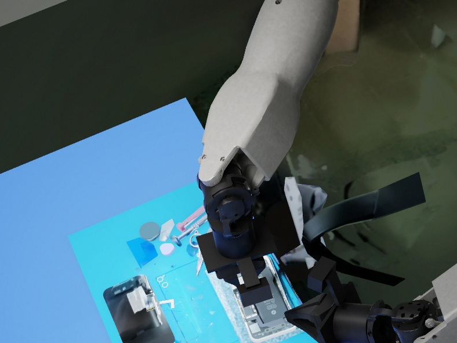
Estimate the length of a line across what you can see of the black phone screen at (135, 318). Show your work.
Real size ≈ 7.5 cm
Opposite edges: (116, 327), (161, 307)
Apparent size = √((161 - 116)² + (327 - 307)²) = 49 px
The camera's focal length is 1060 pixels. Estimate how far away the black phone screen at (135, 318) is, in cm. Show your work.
Distance from the camera = focal length · real size / apparent size = 1060 · 7.5 / 49 = 162.2 cm
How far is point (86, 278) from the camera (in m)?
1.686
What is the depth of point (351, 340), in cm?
146.7
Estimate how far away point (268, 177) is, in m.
1.427
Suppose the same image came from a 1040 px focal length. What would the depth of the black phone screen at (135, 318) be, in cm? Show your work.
Distance from the camera = focal length · real size / apparent size = 1040 · 7.5 / 49 = 159.2 cm
